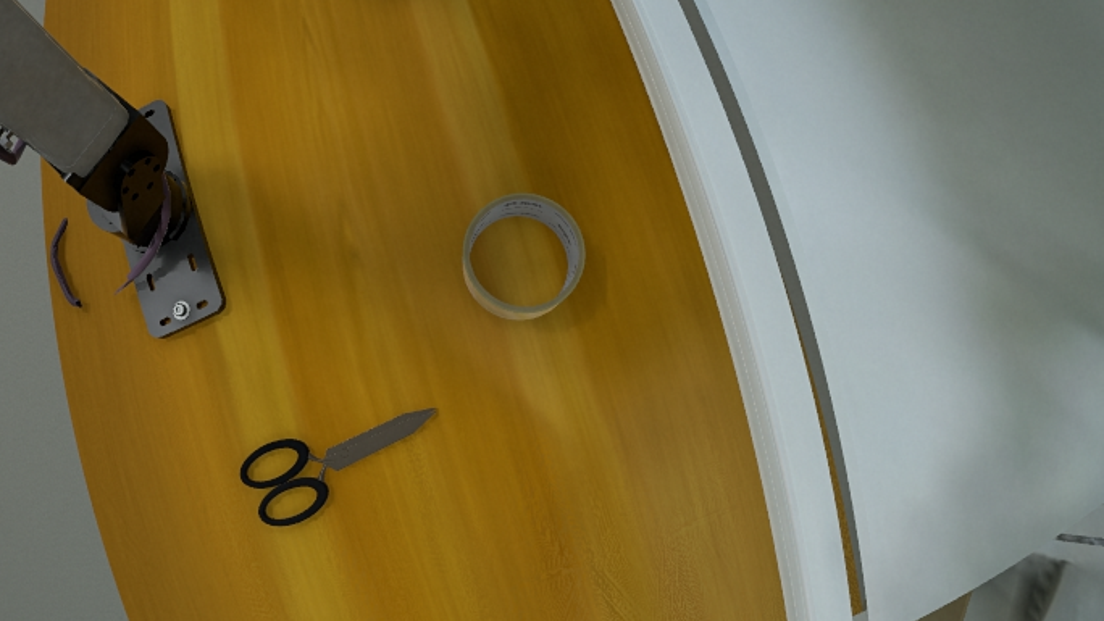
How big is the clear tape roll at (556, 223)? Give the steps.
Actual size ≈ 8.8 cm
Opposite edges: (524, 193), (524, 319)
Size in pixels = 319 - 193 = 126 px
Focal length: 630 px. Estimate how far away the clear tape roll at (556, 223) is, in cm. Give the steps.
Depth = focal length · actual size / size in pixels = 630 · 8.8 / 126 = 44.0 cm
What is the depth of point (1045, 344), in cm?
31.0
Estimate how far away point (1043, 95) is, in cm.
32.9
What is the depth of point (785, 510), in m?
0.32
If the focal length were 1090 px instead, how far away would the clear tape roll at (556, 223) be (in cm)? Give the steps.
Depth = focal length · actual size / size in pixels = 1090 · 8.8 / 126 = 76.1 cm
